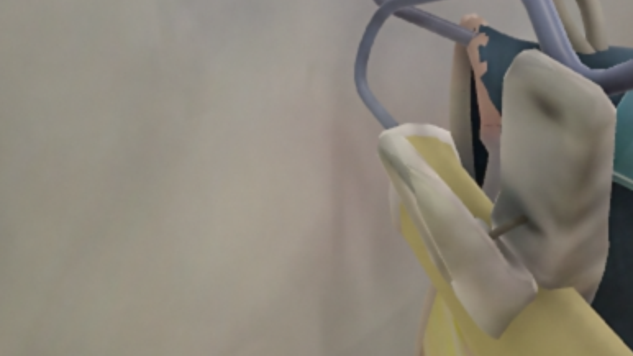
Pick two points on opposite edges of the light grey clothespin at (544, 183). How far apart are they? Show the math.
Real size ≈ 3.1 cm
Opposite edges: (429, 254), (614, 142)
Size in pixels = sqrt((614 - 429)^2 + (254 - 142)^2) = 216 px
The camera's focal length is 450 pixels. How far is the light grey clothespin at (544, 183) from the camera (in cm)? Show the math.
Depth = focal length * real size / size in pixels = 450 * 3.1 / 216 = 6.5 cm
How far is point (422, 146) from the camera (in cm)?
10.1
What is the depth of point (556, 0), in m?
0.10
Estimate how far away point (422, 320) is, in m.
0.13
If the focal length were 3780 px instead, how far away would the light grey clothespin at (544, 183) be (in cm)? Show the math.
Depth = focal length * real size / size in pixels = 3780 * 3.1 / 216 = 54.2 cm
